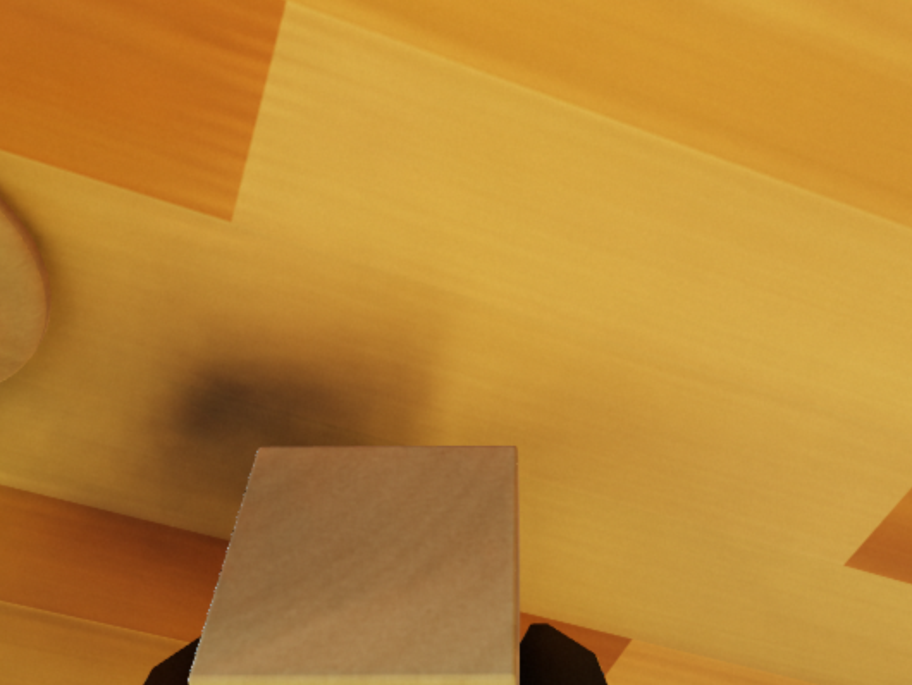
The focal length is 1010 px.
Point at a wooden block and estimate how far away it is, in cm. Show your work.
Location: (303, 665)
Opposite edges: (203, 630), (519, 630)
Apparent span = 519 − 203 = 316 px
Actual span ≈ 2.9 cm
Distance from the camera = focal length × actual span / apparent span = 1010 × 2.9 / 316 = 9.3 cm
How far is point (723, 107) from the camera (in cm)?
11.8
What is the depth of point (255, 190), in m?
0.12
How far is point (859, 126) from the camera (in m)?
0.12
